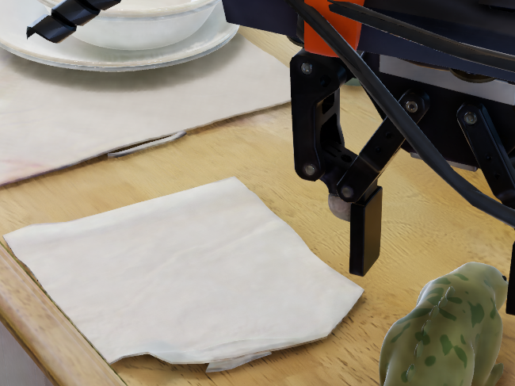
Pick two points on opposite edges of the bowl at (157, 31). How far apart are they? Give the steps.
Physical span ≈ 8.6 cm
Edges: (79, 39), (207, 18)
Span in the image = √((207 − 79)² + (39 − 18)²) = 130 px
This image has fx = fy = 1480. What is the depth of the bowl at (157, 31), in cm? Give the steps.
Depth = focal length × physical span ÷ span in the image = 1480 × 8.6 ÷ 130 = 97.9 cm
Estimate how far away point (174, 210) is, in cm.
84.1
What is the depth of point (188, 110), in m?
0.94
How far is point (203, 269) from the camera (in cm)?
79.0
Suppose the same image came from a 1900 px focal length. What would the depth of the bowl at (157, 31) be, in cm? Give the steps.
Depth = focal length × physical span ÷ span in the image = 1900 × 8.6 ÷ 130 = 125.7 cm
